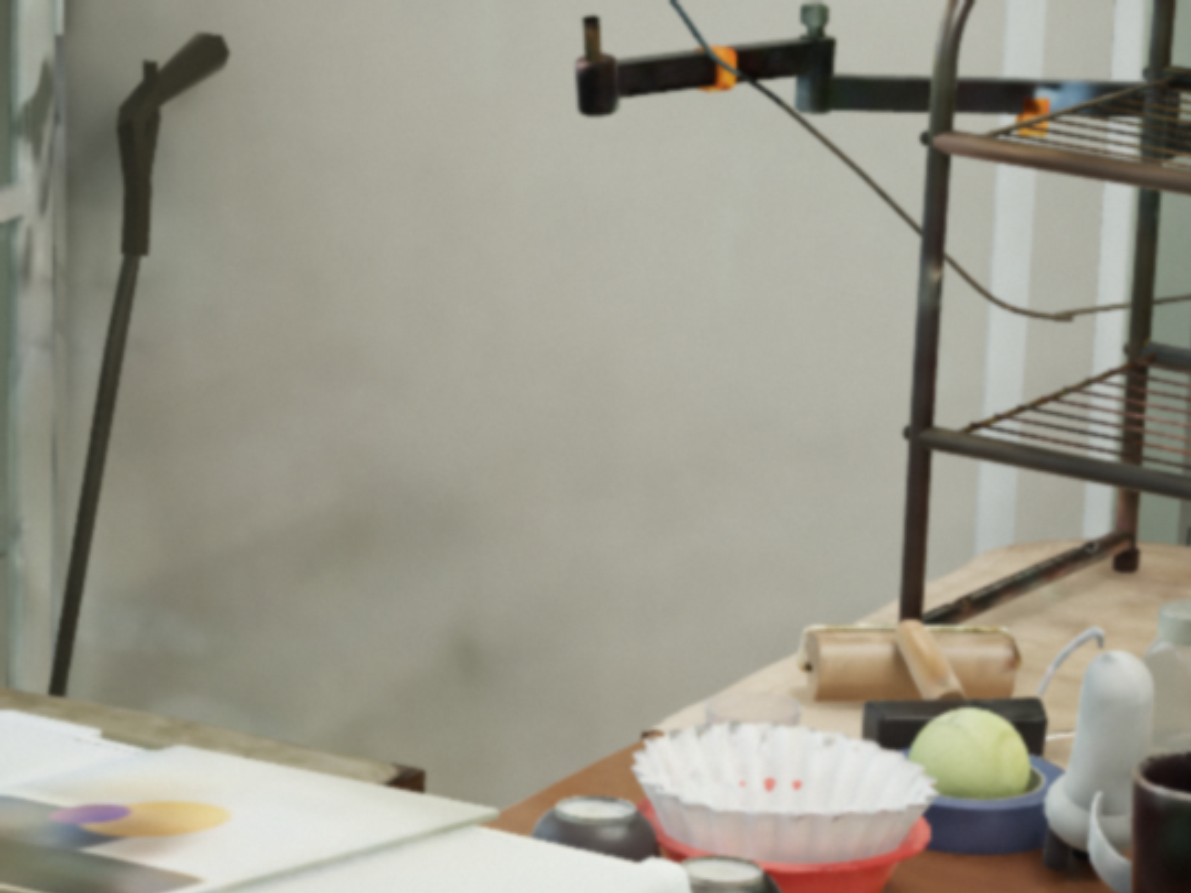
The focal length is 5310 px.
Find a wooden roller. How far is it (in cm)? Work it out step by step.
Pixel: (978, 660)
Edges: (798, 664), (1021, 657)
Size in pixels = √((1021 − 798)² + (664 − 657)²) = 223 px
True size ≈ 12.8 cm
Depth = focal length × true size / size in pixels = 5310 × 12.8 / 223 = 304.8 cm
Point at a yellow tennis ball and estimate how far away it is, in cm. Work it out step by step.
Pixel: (953, 752)
Edges: (908, 752), (1027, 752)
Size in pixels = 1027 − 908 = 119 px
True size ≈ 6.3 cm
Depth = focal length × true size / size in pixels = 5310 × 6.3 / 119 = 281.1 cm
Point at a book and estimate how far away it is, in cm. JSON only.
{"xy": [204, 841], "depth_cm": 212.0}
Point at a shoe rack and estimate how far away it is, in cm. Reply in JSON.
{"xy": [1154, 106], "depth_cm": 316.4}
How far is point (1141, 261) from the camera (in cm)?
329.5
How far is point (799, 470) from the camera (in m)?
4.555
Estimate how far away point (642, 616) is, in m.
4.640
